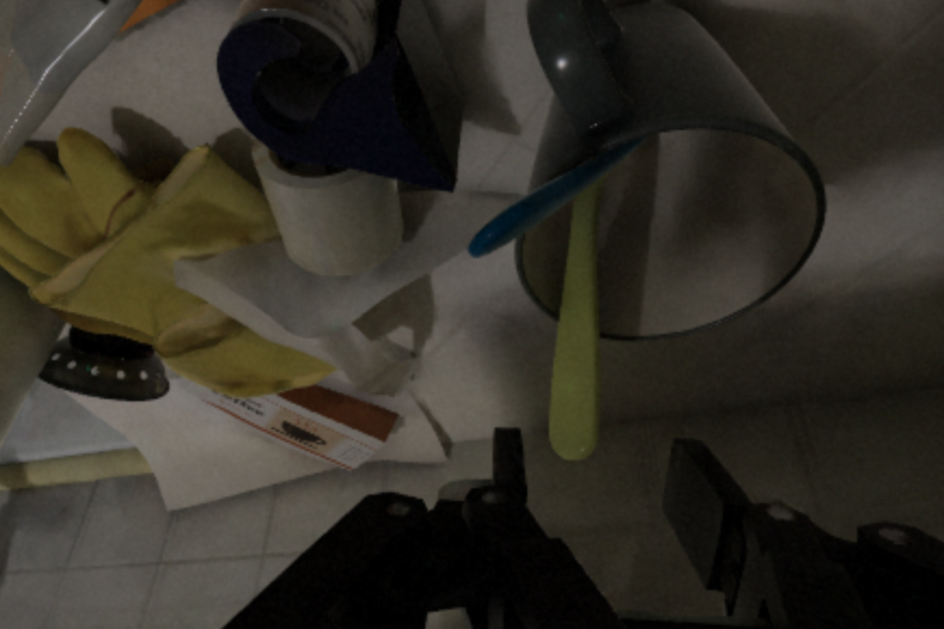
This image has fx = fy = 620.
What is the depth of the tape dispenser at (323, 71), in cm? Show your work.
Real size ≈ 9.3 cm
Edge pixels: (217, 62), (455, 84)
Size in pixels = sqrt((455 - 217)^2 + (84 - 62)^2) = 239 px
Depth = focal length * real size / size in pixels = 620 * 9.3 / 239 = 24.1 cm
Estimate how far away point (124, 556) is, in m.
0.587
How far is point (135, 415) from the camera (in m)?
0.526
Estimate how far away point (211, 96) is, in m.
0.280
